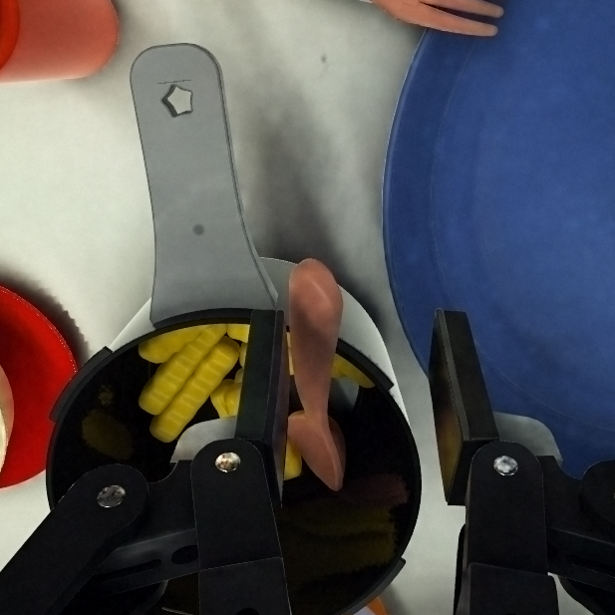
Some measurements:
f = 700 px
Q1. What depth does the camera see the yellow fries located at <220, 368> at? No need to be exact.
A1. 27 cm

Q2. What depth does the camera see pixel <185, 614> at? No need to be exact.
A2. 24 cm

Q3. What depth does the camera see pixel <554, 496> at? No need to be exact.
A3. 12 cm

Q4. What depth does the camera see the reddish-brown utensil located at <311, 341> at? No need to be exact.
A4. 17 cm

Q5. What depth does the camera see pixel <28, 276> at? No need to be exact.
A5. 28 cm

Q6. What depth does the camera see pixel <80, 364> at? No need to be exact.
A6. 29 cm

